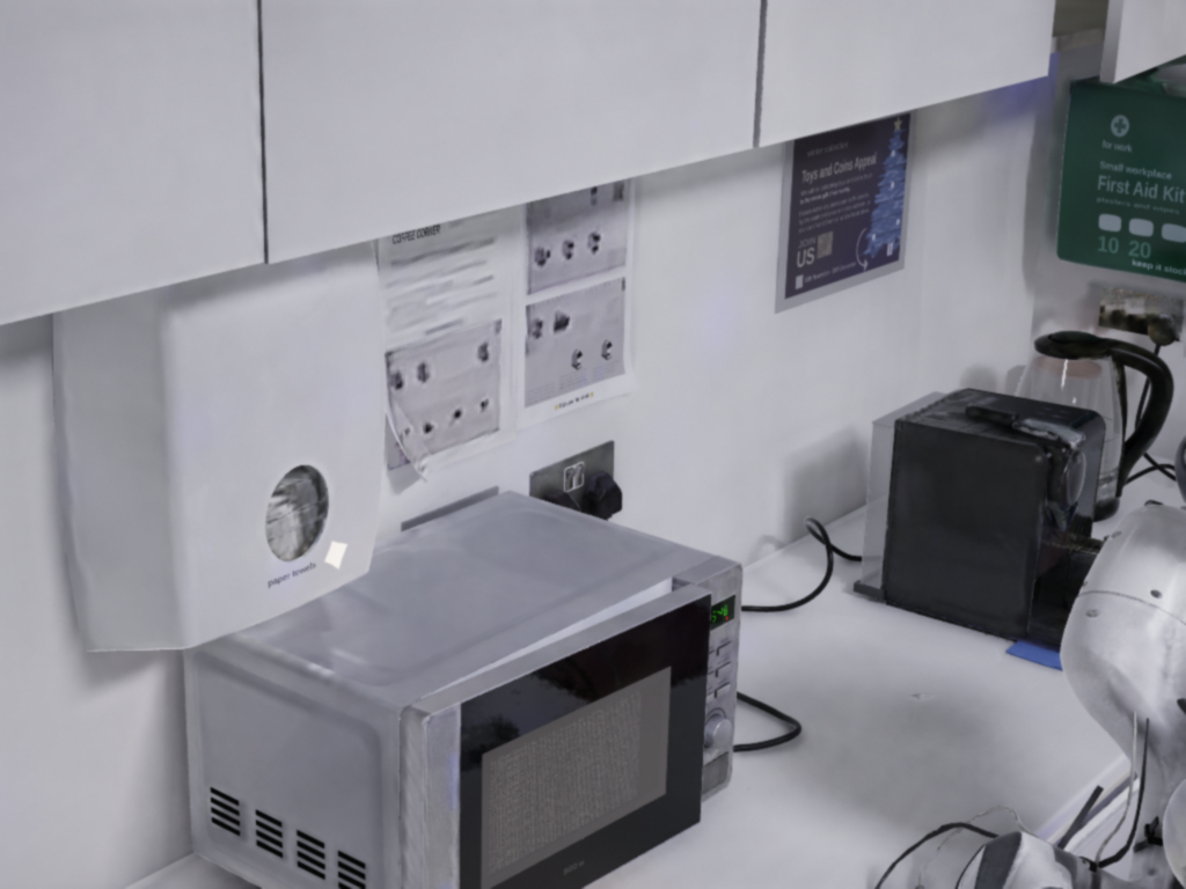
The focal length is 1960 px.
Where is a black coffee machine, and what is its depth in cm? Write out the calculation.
Position in the image: (987, 571)
Edge pixels: (956, 624), (1013, 396)
Size in the image = sqrt((1013 - 956)^2 + (624 - 396)^2) = 235 px
True size: about 28.7 cm
Depth = focal length * true size / size in the image = 1960 * 28.7 / 235 = 239.4 cm
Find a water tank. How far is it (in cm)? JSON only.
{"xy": [878, 446], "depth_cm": 234.6}
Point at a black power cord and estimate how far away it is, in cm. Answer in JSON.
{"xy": [821, 587], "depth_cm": 234.1}
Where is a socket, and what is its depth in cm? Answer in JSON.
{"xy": [553, 474], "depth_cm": 210.8}
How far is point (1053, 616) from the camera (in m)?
2.36
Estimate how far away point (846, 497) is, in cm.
265.6
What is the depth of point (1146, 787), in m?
1.67
